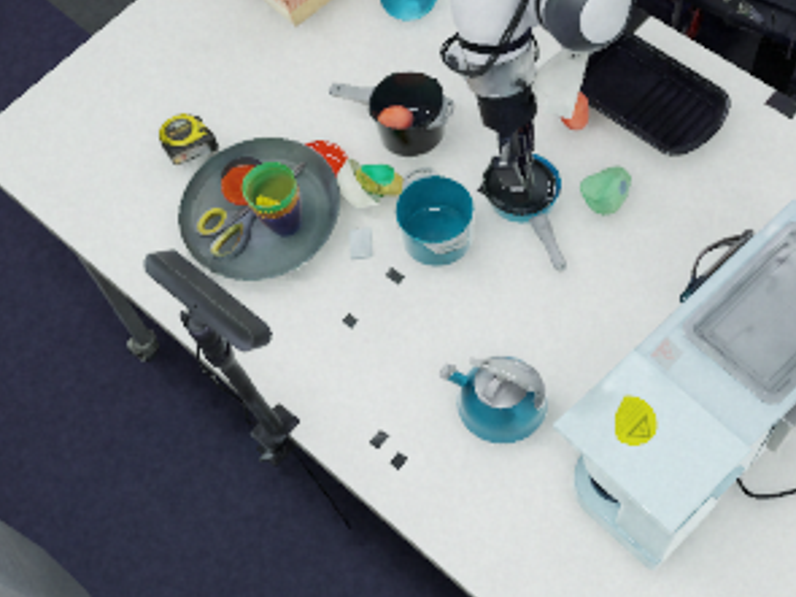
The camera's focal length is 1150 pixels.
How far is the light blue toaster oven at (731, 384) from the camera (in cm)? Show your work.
Real size ≈ 20.5 cm
Edge pixels: (663, 321), (790, 437)
Size in the image = sqrt((790 - 663)^2 + (437 - 321)^2) = 172 px
Depth = focal length * real size / size in the image = 1150 * 20.5 / 172 = 137.1 cm
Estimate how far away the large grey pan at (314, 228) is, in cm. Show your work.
Real size ≈ 24.8 cm
Edge pixels: (178, 209), (339, 209)
Size in the image = 339 - 178 = 161 px
Depth = focal length * real size / size in the image = 1150 * 24.8 / 161 = 177.1 cm
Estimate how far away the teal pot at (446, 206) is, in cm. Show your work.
Real size ≈ 13.6 cm
Edge pixels: (429, 264), (438, 172)
Size in the image = sqrt((438 - 429)^2 + (264 - 172)^2) = 92 px
Depth = focal length * real size / size in the image = 1150 * 13.6 / 92 = 170.0 cm
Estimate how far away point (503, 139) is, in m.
1.456
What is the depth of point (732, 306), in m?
1.420
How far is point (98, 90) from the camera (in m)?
1.895
